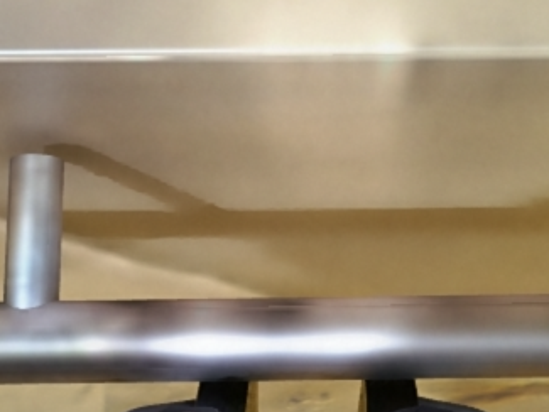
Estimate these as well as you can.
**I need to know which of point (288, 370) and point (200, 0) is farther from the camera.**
point (288, 370)

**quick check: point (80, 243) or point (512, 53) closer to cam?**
point (512, 53)

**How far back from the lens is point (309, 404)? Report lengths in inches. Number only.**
32.1

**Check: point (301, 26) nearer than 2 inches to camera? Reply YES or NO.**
NO

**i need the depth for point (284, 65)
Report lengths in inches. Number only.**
5.6

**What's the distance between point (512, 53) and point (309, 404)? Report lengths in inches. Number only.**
27.3

